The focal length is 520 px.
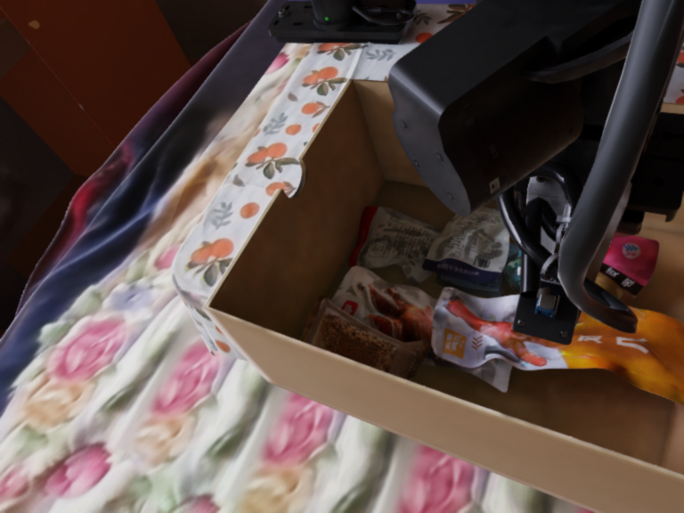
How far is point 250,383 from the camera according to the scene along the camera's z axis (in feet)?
2.431

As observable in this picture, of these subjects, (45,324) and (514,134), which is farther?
(45,324)

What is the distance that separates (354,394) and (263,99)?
2.935 feet

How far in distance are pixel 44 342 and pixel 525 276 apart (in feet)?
2.803

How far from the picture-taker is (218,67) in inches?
48.06

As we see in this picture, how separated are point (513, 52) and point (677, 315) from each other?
0.301m

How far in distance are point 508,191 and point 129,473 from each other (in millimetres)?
660

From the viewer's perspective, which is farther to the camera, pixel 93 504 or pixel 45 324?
pixel 45 324

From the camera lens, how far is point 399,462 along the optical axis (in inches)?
25.26

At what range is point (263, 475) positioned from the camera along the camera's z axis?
2.188 ft

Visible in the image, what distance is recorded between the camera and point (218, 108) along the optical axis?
1.132 meters

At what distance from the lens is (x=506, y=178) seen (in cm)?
21.3

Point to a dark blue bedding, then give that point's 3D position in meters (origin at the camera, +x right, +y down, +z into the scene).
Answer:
(65, 291), at (-0.486, 0.062, 0.912)

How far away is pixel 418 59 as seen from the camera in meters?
0.201

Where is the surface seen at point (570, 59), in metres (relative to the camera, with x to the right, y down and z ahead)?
(0.088, -0.076, 0.199)

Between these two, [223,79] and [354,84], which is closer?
[354,84]

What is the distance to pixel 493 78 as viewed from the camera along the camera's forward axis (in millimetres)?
186

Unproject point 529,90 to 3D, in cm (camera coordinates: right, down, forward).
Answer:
(7.2, -6.4, 20.0)
